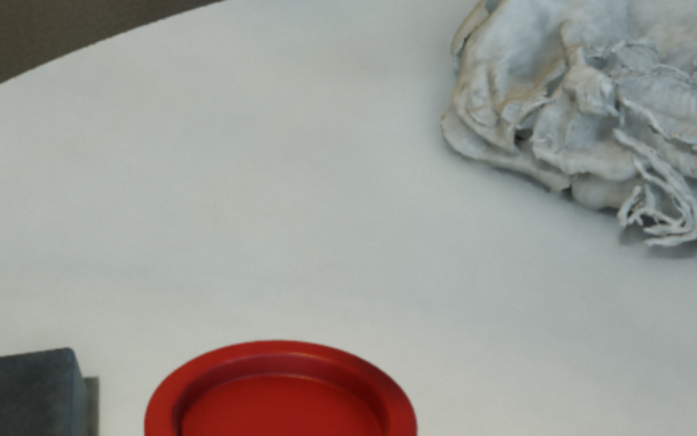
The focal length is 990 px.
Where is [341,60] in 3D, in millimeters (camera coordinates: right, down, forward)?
(-4, -86, 540)

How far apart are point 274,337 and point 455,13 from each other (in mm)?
266

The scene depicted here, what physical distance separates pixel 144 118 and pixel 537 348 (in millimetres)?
241

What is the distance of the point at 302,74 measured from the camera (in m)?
0.53

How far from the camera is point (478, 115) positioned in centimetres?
45.0

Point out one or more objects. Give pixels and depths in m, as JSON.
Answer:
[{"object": "grey cloth", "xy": [652, 122], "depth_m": 0.393}]

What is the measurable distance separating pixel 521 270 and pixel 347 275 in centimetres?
7.0

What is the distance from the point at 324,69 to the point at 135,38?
0.393 feet

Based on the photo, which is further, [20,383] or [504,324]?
[504,324]

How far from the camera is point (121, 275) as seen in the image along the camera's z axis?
16.29 inches

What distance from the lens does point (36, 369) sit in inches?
13.28

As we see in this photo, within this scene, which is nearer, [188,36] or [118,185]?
[118,185]

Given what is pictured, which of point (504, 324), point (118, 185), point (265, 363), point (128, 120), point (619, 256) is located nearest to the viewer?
point (265, 363)

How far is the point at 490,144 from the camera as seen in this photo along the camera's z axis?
45.7cm

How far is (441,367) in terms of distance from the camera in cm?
36.8

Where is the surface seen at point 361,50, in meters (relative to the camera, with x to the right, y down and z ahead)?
(0.007, -0.092, 0.547)

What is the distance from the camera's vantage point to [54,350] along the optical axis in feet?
1.13

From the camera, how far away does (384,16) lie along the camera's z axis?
0.57 meters
